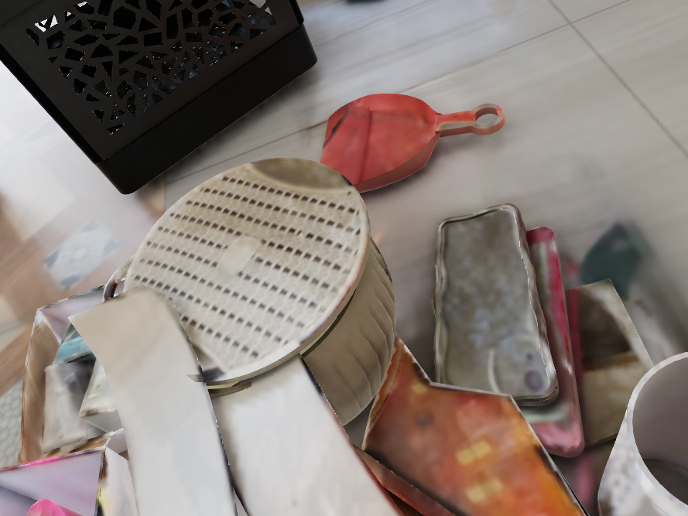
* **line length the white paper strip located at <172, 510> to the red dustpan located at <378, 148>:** 0.422 metres
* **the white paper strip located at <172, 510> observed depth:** 0.309 metres
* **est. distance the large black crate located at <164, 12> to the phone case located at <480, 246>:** 0.391 metres
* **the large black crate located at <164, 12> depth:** 0.591 metres
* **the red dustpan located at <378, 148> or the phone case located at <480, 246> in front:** the phone case
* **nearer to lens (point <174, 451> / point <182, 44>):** point <174, 451>
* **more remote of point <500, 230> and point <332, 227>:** point <500, 230>
